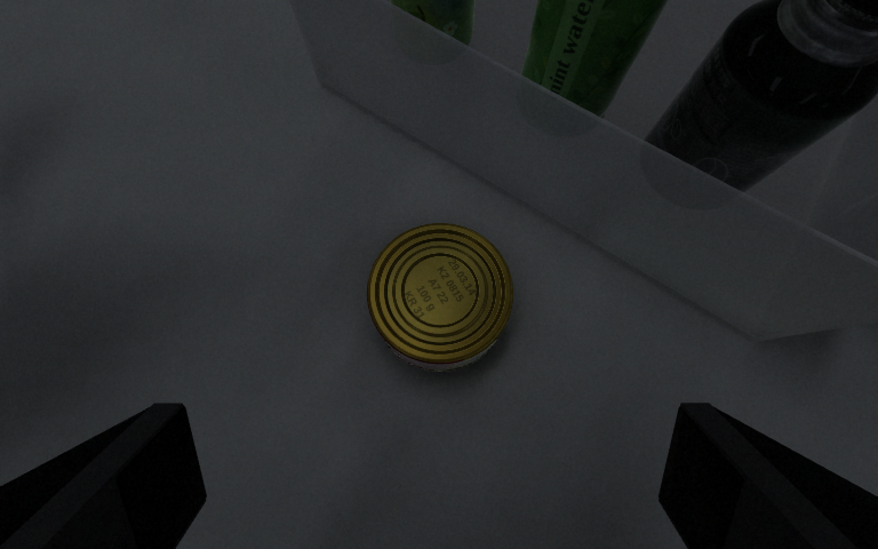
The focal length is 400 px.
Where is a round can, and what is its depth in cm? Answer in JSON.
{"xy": [425, 316], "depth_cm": 19.7}
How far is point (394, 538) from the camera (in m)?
0.195
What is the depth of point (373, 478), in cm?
20.3
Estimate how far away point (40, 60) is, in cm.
29.4
